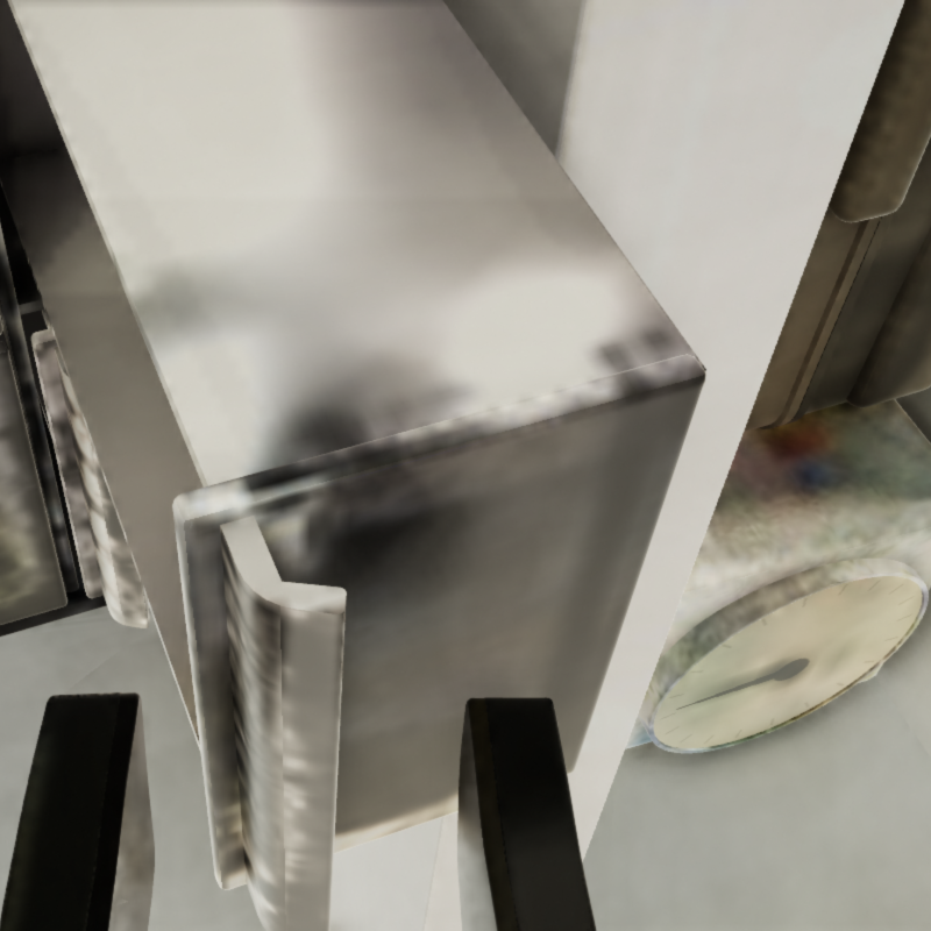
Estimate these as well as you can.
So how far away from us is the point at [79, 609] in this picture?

In camera coordinates, the point at [79, 609] has a depth of 26.5 cm.

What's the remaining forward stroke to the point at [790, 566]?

Along where the gripper points, the separation between its tips and the point at [790, 566] is 28.3 cm.

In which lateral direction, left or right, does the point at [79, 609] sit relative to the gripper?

To reach the point at [79, 609], the hand has to go left.

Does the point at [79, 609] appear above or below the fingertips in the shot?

In the shot, the point at [79, 609] is above the fingertips.

